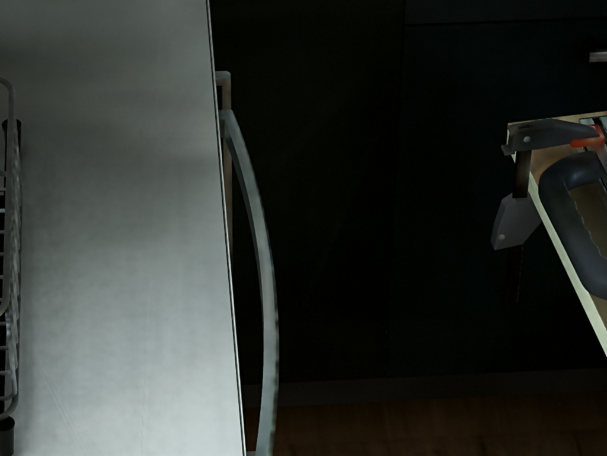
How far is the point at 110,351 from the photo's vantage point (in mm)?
2034

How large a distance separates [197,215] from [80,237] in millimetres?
117

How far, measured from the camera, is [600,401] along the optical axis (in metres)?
3.319

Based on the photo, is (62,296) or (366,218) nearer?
(62,296)

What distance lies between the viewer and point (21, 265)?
2068mm

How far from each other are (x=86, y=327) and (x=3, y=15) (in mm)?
521

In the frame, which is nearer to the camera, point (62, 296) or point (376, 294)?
point (62, 296)

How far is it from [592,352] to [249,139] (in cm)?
63.2

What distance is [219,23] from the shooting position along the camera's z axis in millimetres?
2763

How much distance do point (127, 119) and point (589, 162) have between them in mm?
498

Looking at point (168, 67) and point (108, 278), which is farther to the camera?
point (168, 67)

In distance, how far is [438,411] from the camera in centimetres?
329.9

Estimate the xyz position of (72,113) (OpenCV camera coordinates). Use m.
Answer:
(-0.239, -0.118, 2.311)

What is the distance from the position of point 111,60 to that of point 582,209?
527 millimetres

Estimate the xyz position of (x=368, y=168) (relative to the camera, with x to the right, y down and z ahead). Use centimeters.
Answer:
(8.5, -7.7, 292.9)

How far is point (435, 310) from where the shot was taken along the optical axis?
10.160 feet

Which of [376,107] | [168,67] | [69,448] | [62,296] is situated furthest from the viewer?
[376,107]

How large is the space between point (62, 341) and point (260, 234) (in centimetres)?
31.9

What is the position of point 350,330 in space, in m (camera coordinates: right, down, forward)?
(0.065, 0.142, 3.108)

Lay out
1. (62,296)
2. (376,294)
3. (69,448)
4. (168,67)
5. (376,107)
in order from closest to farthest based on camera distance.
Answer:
(69,448), (62,296), (168,67), (376,107), (376,294)

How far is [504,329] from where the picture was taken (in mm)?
3131

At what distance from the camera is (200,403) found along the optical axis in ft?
6.507

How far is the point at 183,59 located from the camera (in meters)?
2.388
